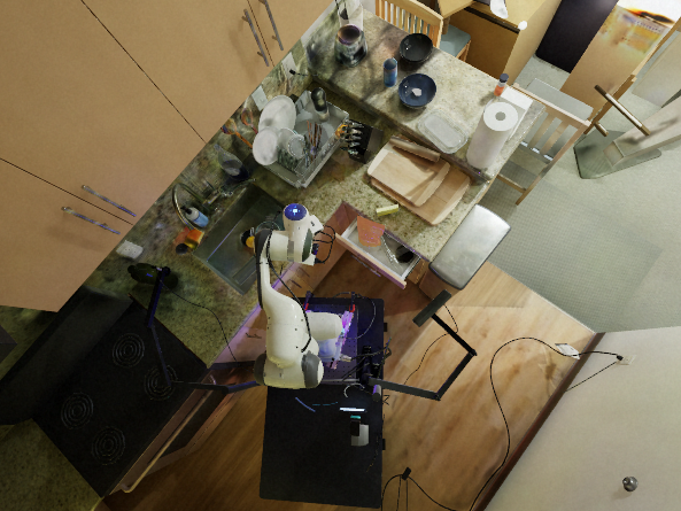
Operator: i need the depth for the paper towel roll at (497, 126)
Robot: 1.36 m.
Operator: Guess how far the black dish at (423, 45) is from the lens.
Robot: 1.85 m.
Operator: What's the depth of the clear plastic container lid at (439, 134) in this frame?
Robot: 1.69 m.
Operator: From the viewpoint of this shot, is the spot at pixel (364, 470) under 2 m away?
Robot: Yes.
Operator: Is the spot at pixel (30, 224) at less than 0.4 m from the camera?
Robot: No.
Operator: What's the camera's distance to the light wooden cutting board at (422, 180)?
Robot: 1.73 m.
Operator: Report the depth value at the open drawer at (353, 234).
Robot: 1.87 m.
